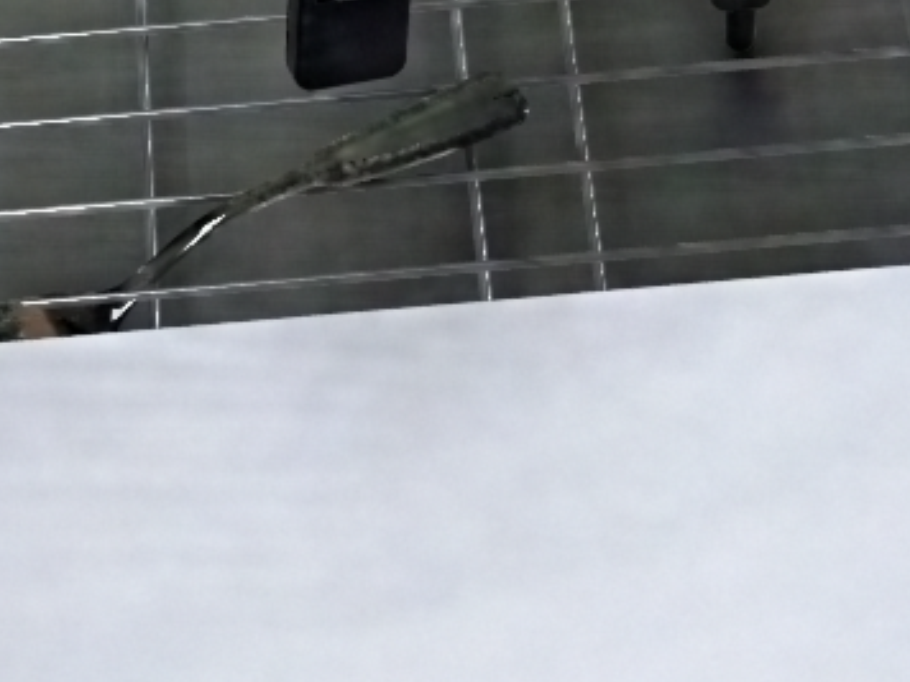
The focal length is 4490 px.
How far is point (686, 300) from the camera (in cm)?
72.5
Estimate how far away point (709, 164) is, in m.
1.065
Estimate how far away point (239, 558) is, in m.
0.695
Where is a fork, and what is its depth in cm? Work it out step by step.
Pixel: (430, 116)
Endpoints: (166, 246), (518, 90)
Span in pixels = √((518 - 166)² + (246 - 90)²) = 385 px
Real span ≈ 9.2 cm
Distance = focal length · real span / span in pixels = 4490 · 9.2 / 385 = 107.3 cm
